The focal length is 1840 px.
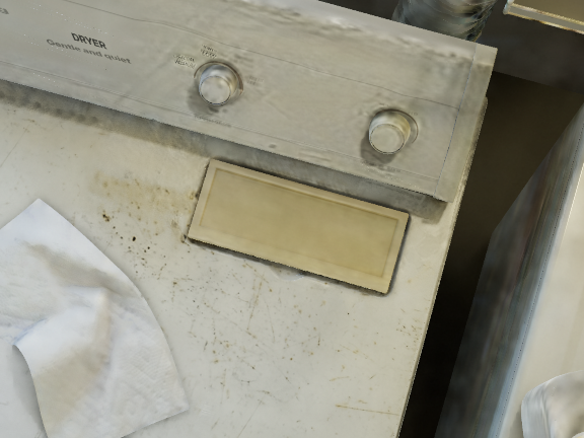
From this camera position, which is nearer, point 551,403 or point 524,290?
point 551,403

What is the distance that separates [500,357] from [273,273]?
0.320m

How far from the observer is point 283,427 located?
192.6 cm

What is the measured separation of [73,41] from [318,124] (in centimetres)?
26.6

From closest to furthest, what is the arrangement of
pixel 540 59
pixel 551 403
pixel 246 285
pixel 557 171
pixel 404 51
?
pixel 551 403, pixel 404 51, pixel 246 285, pixel 557 171, pixel 540 59

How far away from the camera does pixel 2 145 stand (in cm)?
197.5

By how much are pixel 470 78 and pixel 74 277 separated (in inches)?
18.40

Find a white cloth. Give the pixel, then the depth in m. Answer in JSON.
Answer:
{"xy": [107, 388], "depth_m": 1.928}

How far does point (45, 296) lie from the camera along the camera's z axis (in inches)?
76.47

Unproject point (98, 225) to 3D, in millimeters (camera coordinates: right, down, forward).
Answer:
(-206, 7, 1962)

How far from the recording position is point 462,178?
1.968m

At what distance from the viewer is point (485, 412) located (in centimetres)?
209.8

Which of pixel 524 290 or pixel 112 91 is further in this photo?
pixel 524 290

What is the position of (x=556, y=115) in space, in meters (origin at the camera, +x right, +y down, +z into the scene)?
(0.421, -0.166, 2.946)

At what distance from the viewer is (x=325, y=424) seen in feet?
6.317

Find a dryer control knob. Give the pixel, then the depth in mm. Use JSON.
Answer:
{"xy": [212, 82], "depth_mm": 1865}

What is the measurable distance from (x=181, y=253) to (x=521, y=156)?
1099 mm

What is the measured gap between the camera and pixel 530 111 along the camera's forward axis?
294.8 centimetres

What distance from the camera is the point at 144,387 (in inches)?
75.87
